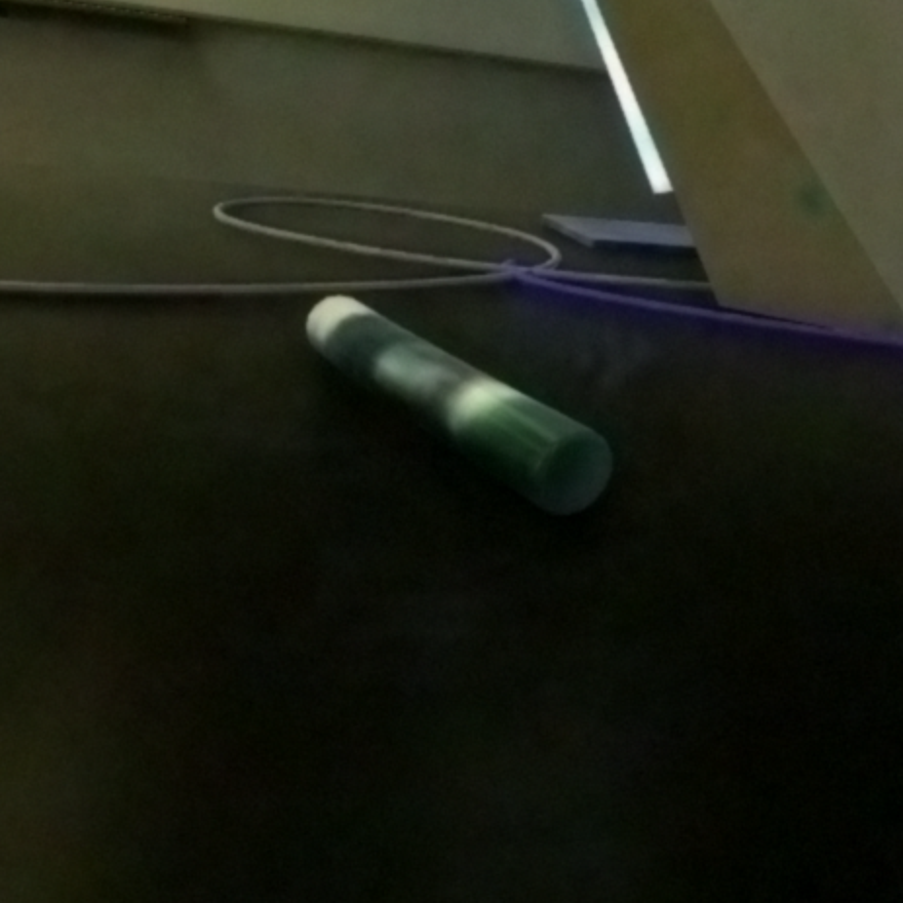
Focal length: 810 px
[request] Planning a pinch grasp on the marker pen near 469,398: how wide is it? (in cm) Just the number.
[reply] 1.7
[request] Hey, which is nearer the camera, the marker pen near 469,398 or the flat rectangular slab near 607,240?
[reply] marker pen
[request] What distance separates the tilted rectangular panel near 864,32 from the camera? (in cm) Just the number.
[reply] 29.3
